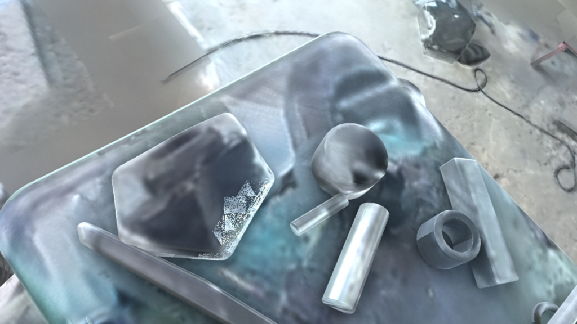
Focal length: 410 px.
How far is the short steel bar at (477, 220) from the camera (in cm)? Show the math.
Physical span ≈ 5.1 cm
Edges: (456, 157), (499, 284)
Apparent span = √((499 − 456)² + (284 − 157)²) = 134 px
Depth = focal length × physical span ÷ apparent span = 410 × 5.1 ÷ 134 = 15.6 cm
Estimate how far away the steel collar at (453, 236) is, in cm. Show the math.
Physical span ≈ 2.3 cm
Edges: (420, 253), (475, 226)
Apparent span = √((475 − 420)² + (253 − 226)²) = 61 px
Depth = focal length × physical span ÷ apparent span = 410 × 2.3 ÷ 61 = 15.5 cm
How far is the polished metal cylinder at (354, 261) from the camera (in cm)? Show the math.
Physical span ≈ 4.0 cm
Edges: (336, 309), (378, 204)
Apparent span = √((378 − 336)² + (309 − 204)²) = 113 px
Depth = focal length × physical span ÷ apparent span = 410 × 4.0 ÷ 113 = 14.5 cm
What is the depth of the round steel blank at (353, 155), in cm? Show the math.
Physical span ≈ 2.9 cm
Edges: (323, 190), (374, 133)
Apparent span = √((374 − 323)² + (190 − 133)²) = 76 px
Depth = focal length × physical span ÷ apparent span = 410 × 2.9 ÷ 76 = 15.6 cm
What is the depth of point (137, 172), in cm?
13.5
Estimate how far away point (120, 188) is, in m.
0.132
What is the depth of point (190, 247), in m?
0.135
